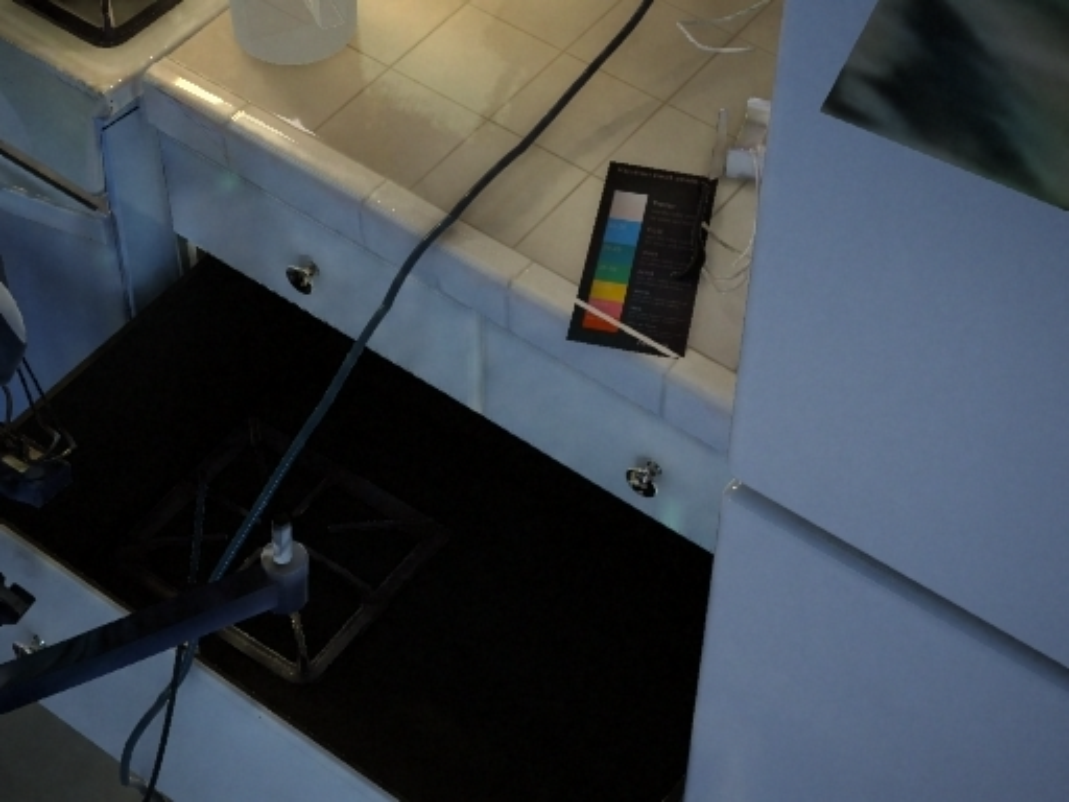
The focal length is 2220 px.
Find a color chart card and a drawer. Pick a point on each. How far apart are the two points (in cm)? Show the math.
Color chart card: at (625, 274), depth ~ 185.4 cm
Drawer: at (581, 406), depth ~ 190.3 cm
Offset across the image ~ 11.6 cm
Depth offset = 190.3 - 185.4 = 4.9 cm
Distance = sqrt(offset across the image**2 + depth offset**2) = sqrt(11.6**2 + 4.9**2) = 12.6 cm
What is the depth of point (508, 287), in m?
1.854
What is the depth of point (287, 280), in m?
2.082
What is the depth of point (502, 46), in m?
2.037
